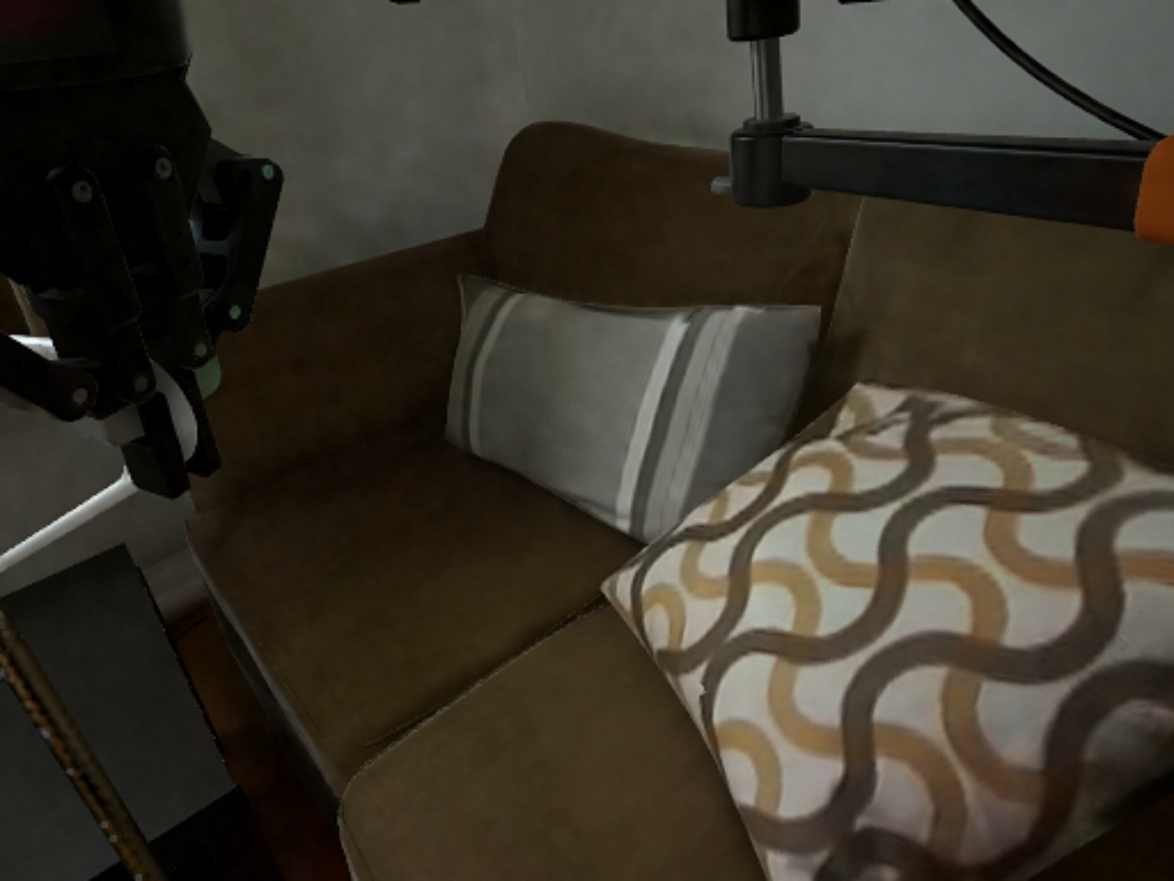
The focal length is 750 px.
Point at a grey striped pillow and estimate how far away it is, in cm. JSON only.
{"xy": [705, 386], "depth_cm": 97.5}
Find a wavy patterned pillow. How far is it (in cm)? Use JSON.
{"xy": [941, 661], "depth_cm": 58.7}
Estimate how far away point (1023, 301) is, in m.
0.764
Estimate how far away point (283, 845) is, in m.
1.173
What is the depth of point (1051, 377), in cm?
75.2
